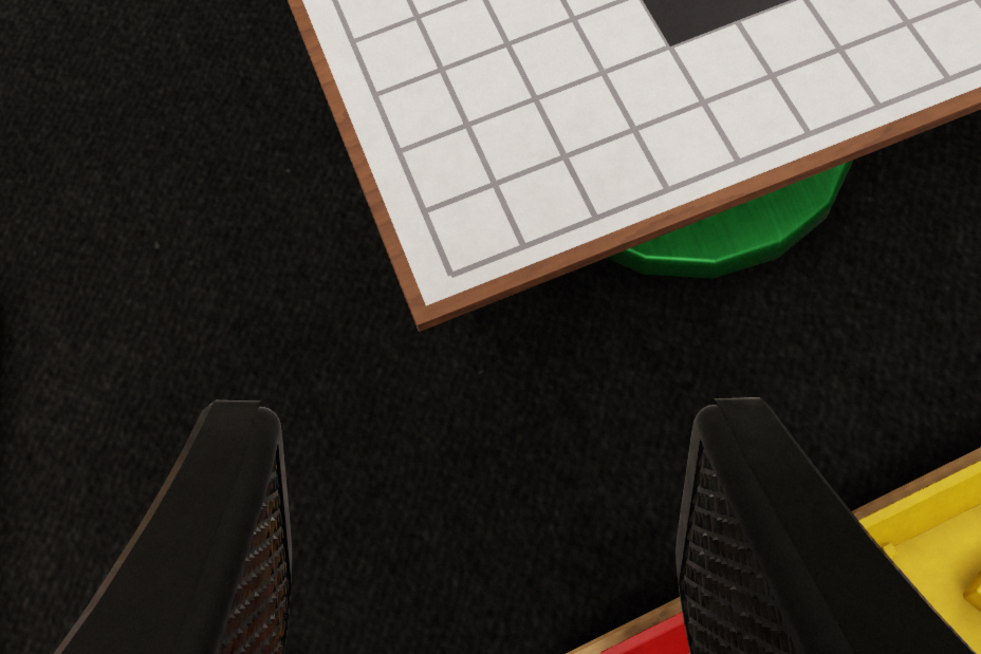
**Question:** How far the fingers are from pixel column 372, row 464, in cm? Leave out the unit.
**Answer:** 22.7

**Question:** What's the depth of pixel column 594, row 37 in this frame, in cm? Leave out the unit.
**Answer:** 25.6

**Question:** How much left-right adjustment before the fingers are lined up with pixel column 594, row 37, in cm?
**Answer:** 3.2 to the right

**Question:** How far must I push the gripper forward so the fingertips line up with pixel column 113, row 295, in cm? Leave out the unit.
**Answer:** 21.5

